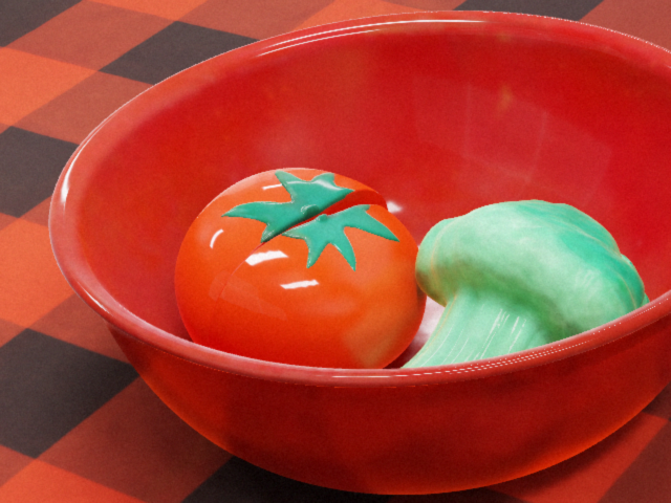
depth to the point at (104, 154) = 0.481 m
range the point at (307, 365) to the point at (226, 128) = 0.087 m
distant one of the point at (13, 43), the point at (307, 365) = The point at (13, 43)
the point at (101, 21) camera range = 0.671 m
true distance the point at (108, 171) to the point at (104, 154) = 0.004 m
